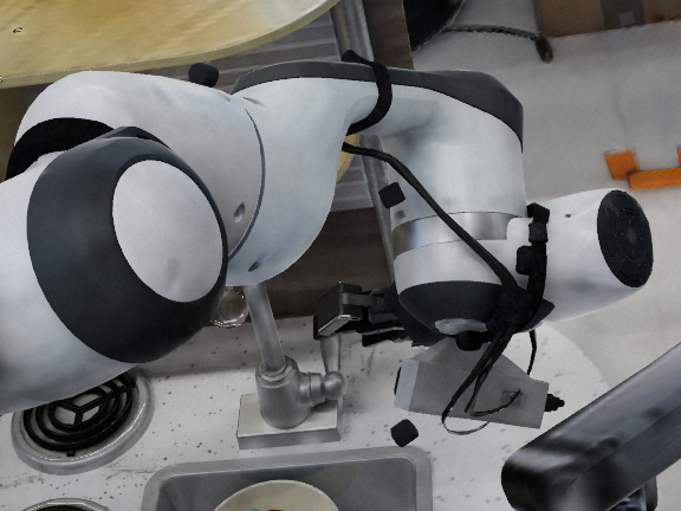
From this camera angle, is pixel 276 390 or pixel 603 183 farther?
pixel 603 183

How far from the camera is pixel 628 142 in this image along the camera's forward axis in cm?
246.0

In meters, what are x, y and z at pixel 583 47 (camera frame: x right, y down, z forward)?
(0.421, -0.359, 2.667)

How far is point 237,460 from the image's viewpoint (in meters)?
1.352

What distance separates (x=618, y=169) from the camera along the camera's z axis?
238.6 cm

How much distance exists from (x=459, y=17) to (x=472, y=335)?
1806 millimetres

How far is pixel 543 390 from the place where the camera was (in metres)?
1.215

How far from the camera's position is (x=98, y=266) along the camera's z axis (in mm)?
671

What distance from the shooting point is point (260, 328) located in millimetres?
1286

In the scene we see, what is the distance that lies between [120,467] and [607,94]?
1.425 meters

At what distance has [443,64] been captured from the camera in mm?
2703

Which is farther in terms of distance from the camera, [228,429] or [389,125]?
[228,429]

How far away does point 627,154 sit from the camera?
236.5 cm

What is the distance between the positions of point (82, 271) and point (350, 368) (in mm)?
755

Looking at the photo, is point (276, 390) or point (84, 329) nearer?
point (84, 329)

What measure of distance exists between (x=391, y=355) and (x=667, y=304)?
87.6cm

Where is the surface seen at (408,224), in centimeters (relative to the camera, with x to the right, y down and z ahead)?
(4.6, -2.1, 104.8)
